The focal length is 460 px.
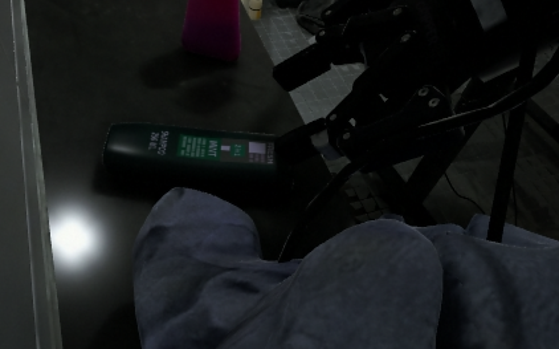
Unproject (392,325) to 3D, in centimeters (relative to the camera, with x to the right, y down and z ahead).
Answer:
(3.1, 4.1, 12.3)

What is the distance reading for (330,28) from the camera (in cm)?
30.5

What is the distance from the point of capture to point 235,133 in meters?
0.343

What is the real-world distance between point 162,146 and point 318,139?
12.0cm

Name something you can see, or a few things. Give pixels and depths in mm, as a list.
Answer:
- pink bottle (215, 0): 376 mm
- dark green black bottle (239, 171): 322 mm

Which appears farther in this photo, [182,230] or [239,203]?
[239,203]

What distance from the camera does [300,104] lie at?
5.612ft

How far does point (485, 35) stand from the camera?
225 mm

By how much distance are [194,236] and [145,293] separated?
38 millimetres

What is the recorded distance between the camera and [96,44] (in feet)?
1.358

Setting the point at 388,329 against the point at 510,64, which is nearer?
the point at 388,329

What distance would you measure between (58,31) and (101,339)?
29.1cm

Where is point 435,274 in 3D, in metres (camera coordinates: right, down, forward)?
(0.043, 0.028, 0.128)

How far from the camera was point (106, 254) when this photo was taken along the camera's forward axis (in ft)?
0.976

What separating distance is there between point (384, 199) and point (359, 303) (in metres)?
1.419

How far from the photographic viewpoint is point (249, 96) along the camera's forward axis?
402 mm

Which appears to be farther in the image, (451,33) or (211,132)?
(211,132)

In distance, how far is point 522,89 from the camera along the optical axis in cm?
14.8
